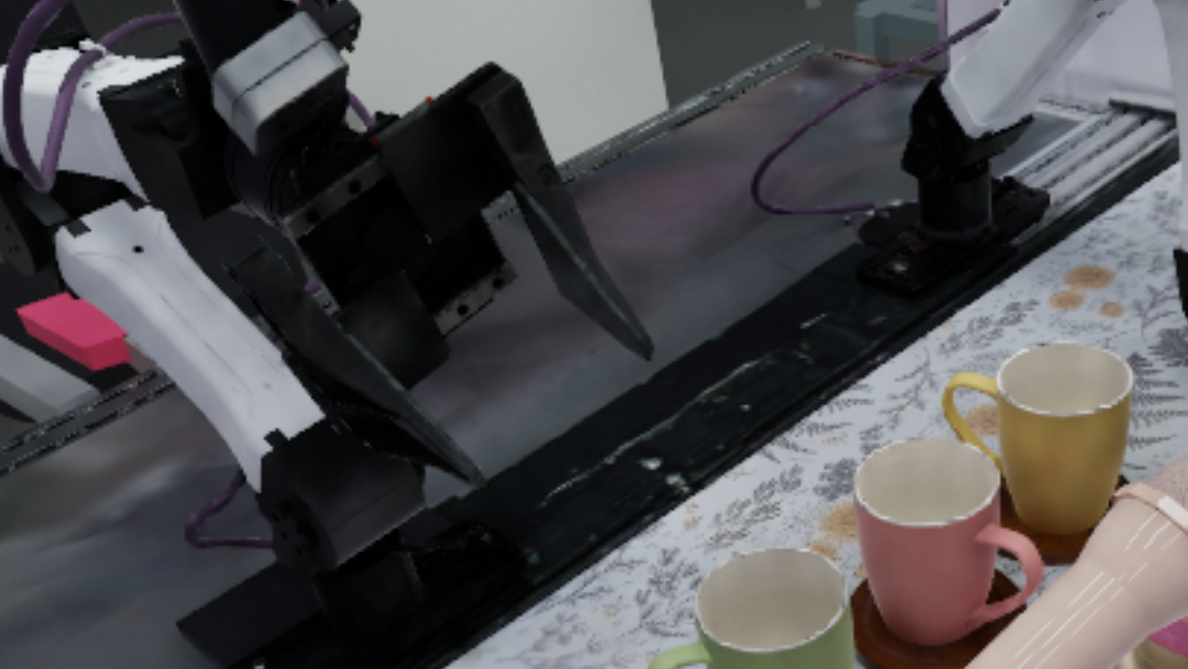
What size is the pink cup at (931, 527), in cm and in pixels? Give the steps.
Real size ~ 11.8 cm
Edges: (889, 443), (980, 624)
Size in pixels = sqrt((980 - 889)**2 + (624 - 443)**2) = 203 px
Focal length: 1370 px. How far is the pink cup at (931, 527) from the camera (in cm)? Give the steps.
Distance from the camera = focal length * real size / size in pixels = 1370 * 11.8 / 203 = 79.6 cm
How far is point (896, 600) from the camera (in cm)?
78.6
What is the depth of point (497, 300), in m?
1.235
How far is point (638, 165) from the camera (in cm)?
142.0
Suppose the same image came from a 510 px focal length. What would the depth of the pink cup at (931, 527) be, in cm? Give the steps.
Distance from the camera = focal length * real size / size in pixels = 510 * 11.8 / 203 = 29.6 cm
